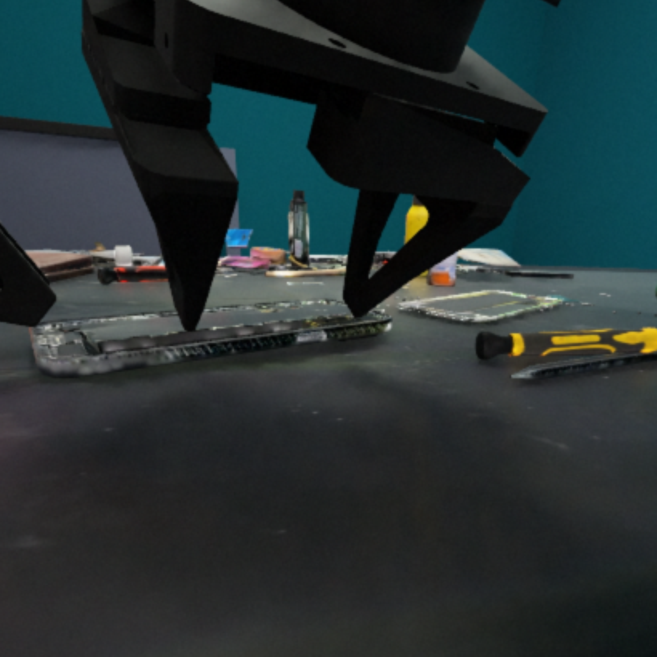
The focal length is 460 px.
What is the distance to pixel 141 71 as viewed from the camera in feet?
0.40

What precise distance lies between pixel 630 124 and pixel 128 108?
6.470 ft

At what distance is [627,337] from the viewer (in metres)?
0.22

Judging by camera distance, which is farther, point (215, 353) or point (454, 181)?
point (215, 353)

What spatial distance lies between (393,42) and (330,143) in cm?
2.5

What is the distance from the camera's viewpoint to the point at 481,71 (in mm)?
143

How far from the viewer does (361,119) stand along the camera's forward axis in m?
0.12

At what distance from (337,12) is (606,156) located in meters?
1.99

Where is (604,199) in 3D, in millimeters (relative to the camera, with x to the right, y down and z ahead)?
(1043, -470, 1711)

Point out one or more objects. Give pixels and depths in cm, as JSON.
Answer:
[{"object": "black phone component", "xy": [217, 327], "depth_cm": 20.3}, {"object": "dark cylinder", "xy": [298, 210], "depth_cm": 63.7}, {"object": "phone screen assembly", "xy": [505, 303], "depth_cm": 38.4}]

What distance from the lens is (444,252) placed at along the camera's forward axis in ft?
0.56

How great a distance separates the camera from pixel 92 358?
18.5 cm

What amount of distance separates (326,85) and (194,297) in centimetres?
7.7

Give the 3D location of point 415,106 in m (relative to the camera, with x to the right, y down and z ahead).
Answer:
(0.022, -0.051, 0.116)

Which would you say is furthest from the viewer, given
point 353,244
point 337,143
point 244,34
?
point 353,244

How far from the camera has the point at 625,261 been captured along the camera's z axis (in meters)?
1.60

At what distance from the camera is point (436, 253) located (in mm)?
170
